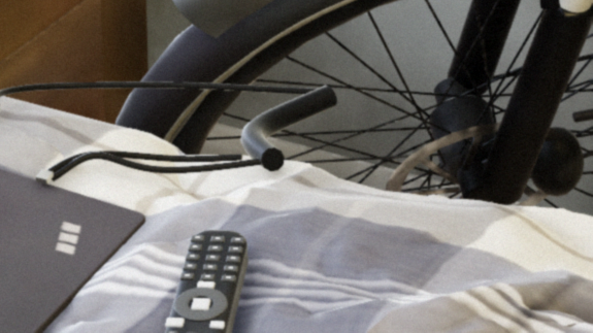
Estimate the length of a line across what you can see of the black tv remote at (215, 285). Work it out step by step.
Real size ≈ 3.6 cm
Edges: (180, 277), (241, 291)
Size in the image = √((241 − 180)² + (291 − 277)²) = 63 px
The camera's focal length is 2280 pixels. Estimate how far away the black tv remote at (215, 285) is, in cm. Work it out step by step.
Distance from the camera = focal length × real size ÷ size in the image = 2280 × 3.6 ÷ 63 = 130.3 cm
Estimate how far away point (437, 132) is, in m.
2.139
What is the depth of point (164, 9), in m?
2.662
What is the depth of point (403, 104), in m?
2.557
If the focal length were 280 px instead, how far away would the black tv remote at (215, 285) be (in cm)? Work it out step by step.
Distance from the camera = focal length × real size ÷ size in the image = 280 × 3.6 ÷ 63 = 16.0 cm
